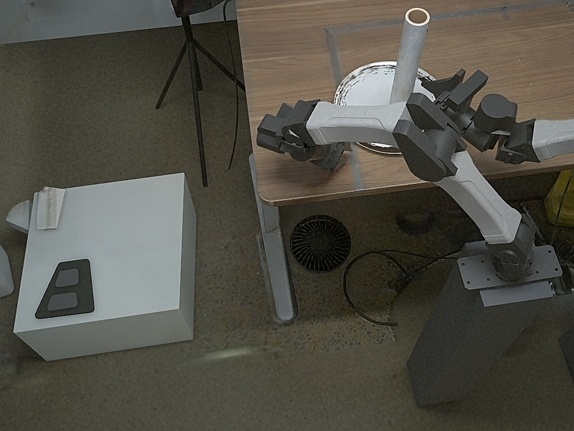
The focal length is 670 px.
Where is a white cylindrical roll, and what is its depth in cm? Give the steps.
Position in the image: (404, 63)
Opposite edges: (398, 54), (420, 59)
Apparent size = sqrt((420 - 398)^2 + (59 - 54)^2) = 23 px
Physical size: about 4.5 cm
Depth = focal length * physical size / apparent size = 670 * 4.5 / 23 = 131.1 cm
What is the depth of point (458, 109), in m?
1.27
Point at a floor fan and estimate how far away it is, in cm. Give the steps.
Position in the image: (324, 249)
Opposite edges: (289, 244), (351, 244)
Apparent size = 351 - 289 = 62 px
Physical size: about 20.8 cm
Depth = focal length * physical size / apparent size = 670 * 20.8 / 62 = 224.8 cm
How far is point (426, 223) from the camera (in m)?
2.38
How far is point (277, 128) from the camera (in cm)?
128.1
